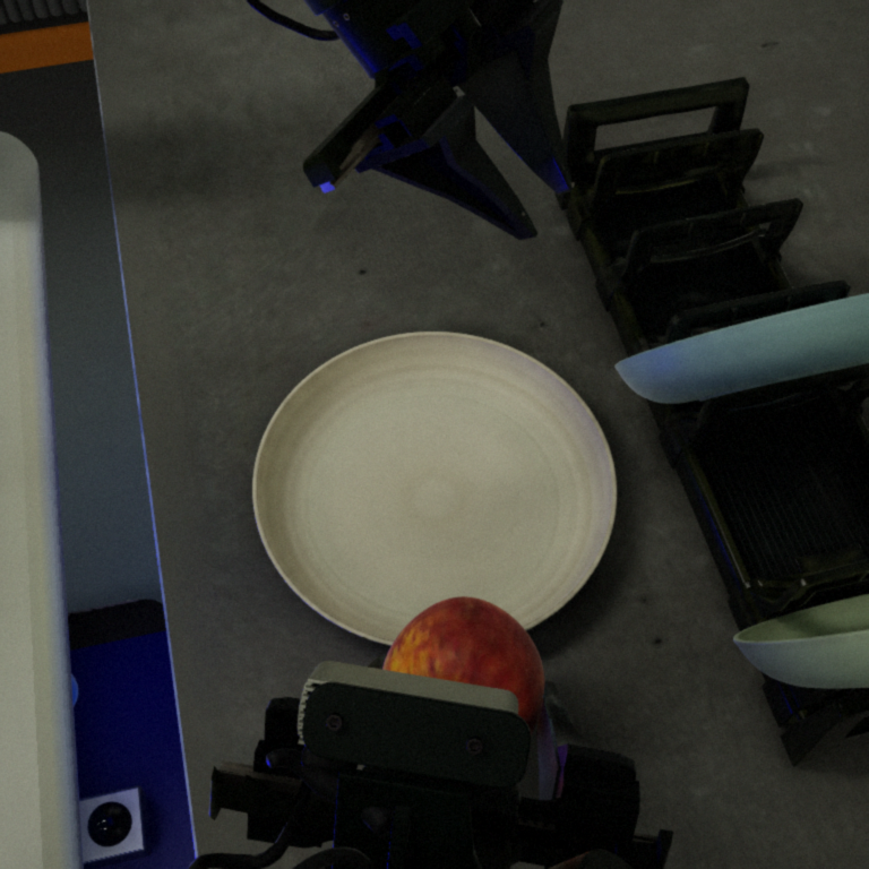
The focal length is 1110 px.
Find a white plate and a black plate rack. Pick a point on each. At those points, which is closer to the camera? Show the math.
White plate: pixel (389, 513), depth ≈ 62.1 cm
Black plate rack: pixel (653, 275), depth ≈ 70.6 cm
Depths: 62.1 < 70.6
Closer: white plate
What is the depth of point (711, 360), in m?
0.507
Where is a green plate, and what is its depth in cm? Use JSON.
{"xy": [822, 643], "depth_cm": 43.8}
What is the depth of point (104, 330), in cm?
161.7
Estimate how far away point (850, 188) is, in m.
0.762
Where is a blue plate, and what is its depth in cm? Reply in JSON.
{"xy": [731, 363], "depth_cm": 50.3}
